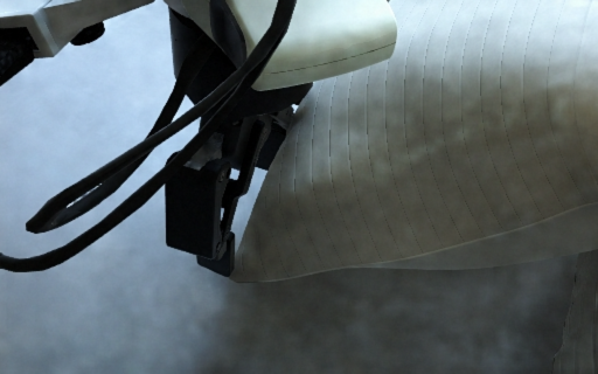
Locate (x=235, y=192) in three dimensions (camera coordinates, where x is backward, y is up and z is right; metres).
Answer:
(-0.380, -0.003, -0.035)

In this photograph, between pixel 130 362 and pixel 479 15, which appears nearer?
pixel 479 15

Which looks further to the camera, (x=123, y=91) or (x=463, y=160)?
(x=123, y=91)

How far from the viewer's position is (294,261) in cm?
41.0

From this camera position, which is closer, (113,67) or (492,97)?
(492,97)

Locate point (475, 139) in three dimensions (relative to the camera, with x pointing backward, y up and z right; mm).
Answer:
(-330, 22, 84)

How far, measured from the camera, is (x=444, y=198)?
35.4 centimetres

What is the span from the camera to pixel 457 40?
1.181 feet

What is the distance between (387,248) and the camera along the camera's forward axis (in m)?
0.381

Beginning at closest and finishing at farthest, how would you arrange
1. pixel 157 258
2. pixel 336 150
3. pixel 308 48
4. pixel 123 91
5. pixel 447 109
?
pixel 308 48 → pixel 447 109 → pixel 336 150 → pixel 157 258 → pixel 123 91

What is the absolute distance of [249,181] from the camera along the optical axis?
38.3 centimetres

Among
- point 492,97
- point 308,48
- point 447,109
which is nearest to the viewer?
point 308,48

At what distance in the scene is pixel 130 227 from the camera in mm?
489

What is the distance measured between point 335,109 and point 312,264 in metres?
0.092

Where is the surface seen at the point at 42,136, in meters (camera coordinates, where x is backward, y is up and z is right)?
(-0.547, 0.040, -0.201)

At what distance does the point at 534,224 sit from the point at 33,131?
1.295ft

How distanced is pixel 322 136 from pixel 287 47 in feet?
0.481

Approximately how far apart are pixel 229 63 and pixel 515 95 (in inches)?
5.14

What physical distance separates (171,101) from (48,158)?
27.4cm

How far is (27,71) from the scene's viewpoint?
598 mm

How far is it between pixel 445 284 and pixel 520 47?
0.202 meters

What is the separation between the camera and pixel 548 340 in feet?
1.497

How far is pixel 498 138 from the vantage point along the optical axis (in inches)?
12.58
